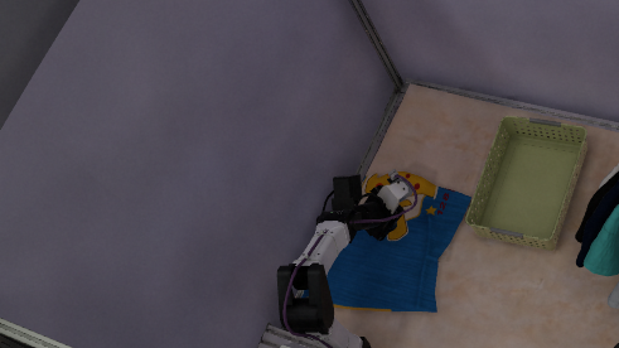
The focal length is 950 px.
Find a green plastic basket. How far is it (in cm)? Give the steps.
Location: (535, 204)
Edges: (507, 241), (547, 120)
Size in pixels = √((547 - 507)² + (241 - 120)²) = 127 px
Actual size ≈ 30.7 cm
Distance from the camera = focal length · actual size / size in pixels = 950 · 30.7 / 127 = 229.6 cm
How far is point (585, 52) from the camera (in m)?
2.102
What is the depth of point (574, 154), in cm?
226.8
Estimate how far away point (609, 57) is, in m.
2.080
